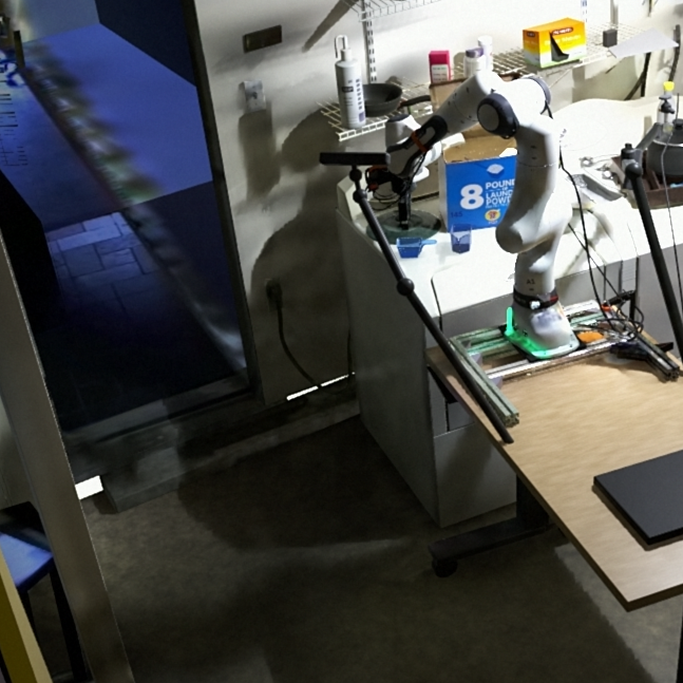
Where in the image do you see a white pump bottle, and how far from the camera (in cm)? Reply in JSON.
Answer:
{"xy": [348, 81], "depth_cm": 348.9}

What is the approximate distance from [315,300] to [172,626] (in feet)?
4.381

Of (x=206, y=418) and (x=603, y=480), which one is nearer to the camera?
(x=603, y=480)

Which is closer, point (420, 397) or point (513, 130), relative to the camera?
point (513, 130)

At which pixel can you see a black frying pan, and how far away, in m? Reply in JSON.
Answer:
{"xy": [382, 103], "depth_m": 3.593}

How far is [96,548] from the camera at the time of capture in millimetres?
3878

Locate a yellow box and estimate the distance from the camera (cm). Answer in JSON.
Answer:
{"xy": [556, 36], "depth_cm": 376.3}

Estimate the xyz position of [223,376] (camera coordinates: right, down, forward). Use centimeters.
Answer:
(-48.2, 14.2, 453.2)

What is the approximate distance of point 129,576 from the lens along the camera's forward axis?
374.0 centimetres

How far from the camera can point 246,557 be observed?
3757 millimetres

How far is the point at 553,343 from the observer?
3.045m

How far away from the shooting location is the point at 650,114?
3.972 meters

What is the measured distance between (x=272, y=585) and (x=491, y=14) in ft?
7.032

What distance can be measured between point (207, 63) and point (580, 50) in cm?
127.4

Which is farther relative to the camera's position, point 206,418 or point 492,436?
point 206,418

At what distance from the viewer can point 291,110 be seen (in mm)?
3812

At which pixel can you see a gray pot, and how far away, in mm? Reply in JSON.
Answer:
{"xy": [674, 166], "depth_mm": 3583}

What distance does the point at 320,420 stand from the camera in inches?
169.00

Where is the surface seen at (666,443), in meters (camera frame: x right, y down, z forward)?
(0.803, 0.253, 2.753)

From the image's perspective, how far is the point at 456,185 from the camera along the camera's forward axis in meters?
3.459

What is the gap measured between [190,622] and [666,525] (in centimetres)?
167.6
